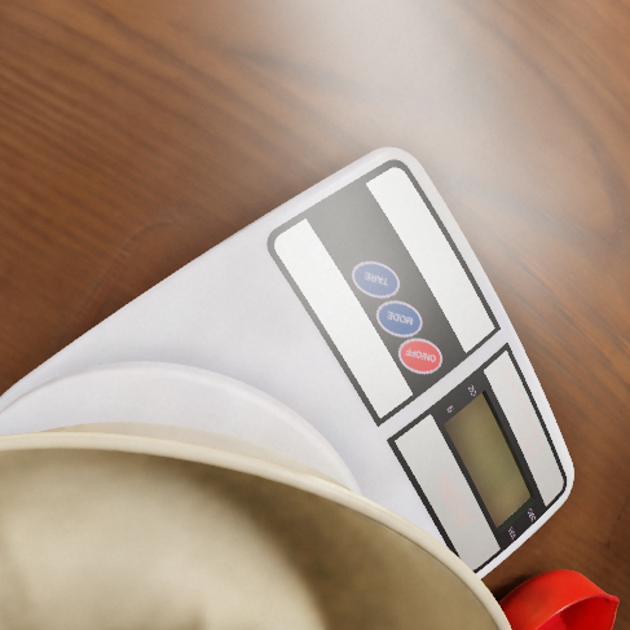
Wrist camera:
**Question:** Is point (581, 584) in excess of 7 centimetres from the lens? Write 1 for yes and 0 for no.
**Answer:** 1

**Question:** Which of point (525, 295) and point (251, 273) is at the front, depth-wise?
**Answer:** Point (251, 273).

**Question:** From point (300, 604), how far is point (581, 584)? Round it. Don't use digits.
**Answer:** Twelve centimetres.

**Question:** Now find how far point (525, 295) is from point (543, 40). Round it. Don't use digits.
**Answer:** Eleven centimetres.

